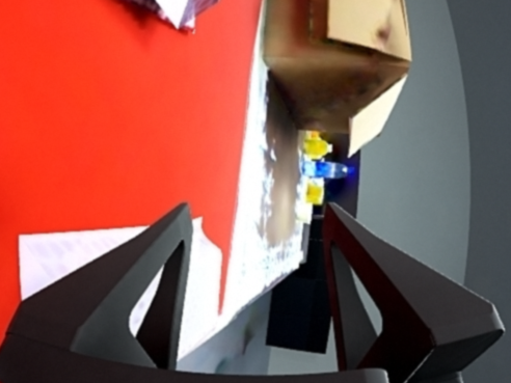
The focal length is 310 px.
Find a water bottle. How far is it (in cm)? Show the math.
Pixel: (340, 169)
Edge pixels: (302, 168), (352, 171)
Apparent span = sqrt((352 - 302)^2 + (171 - 168)^2) = 50 px
Real span: about 20.2 cm
Distance = focal length * real span / apparent span = 310 * 20.2 / 50 = 125.2 cm
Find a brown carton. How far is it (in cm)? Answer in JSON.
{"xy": [308, 35], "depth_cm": 51.7}
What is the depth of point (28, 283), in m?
0.130
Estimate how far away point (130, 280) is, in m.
0.062
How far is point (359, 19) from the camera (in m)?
0.450
